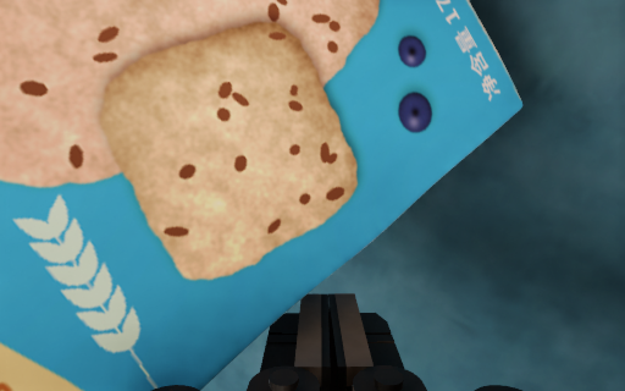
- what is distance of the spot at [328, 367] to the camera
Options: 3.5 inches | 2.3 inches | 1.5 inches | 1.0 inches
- 3.5 inches
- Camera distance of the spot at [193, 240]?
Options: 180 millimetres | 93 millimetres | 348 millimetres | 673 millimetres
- 93 millimetres
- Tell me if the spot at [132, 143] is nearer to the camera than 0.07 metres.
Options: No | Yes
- No
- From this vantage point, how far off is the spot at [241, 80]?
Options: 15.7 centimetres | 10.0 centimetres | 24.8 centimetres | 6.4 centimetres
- 10.0 centimetres
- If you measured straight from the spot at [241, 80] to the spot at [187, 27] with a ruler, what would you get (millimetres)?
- 14 millimetres
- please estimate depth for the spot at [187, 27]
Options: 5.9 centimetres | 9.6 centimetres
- 9.6 centimetres
